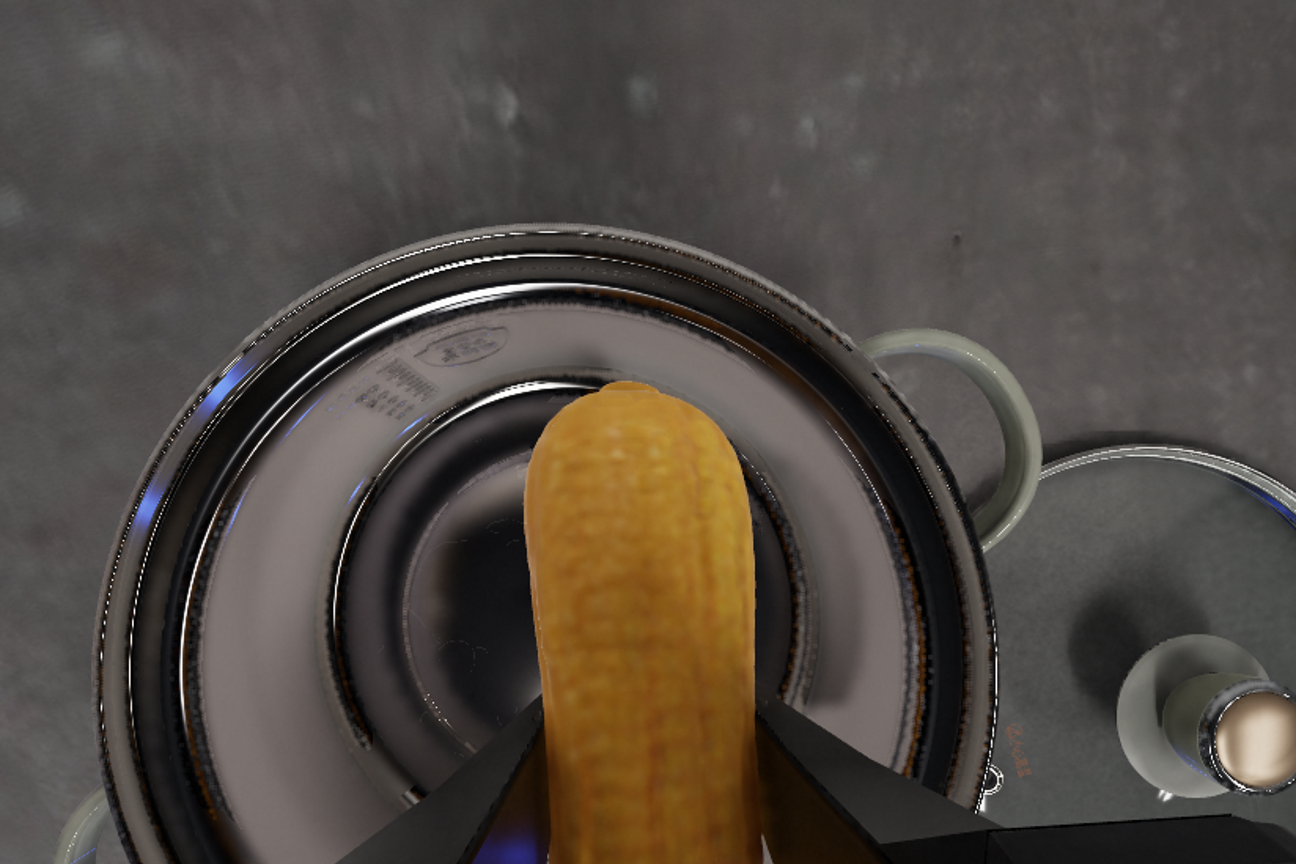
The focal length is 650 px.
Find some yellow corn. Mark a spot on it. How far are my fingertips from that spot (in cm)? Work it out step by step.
Where the fingertips would meet: at (645, 713), depth ≈ 13.0 cm
Yellow corn: at (611, 520), depth ≈ 10.1 cm
Forward = object depth - fingertip depth = 10.1 - 13.0 = -2.9 cm
Right of the fingertips ≈ -0.7 cm
Down from the fingertips ≈ -3.9 cm
Distance = √(forward² + right² + down²) = √((-2.9)² + (-0.7)² + (-3.9)²) = 4.9 cm
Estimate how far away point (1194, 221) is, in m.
0.311
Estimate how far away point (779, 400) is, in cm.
19.1
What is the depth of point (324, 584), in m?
0.251
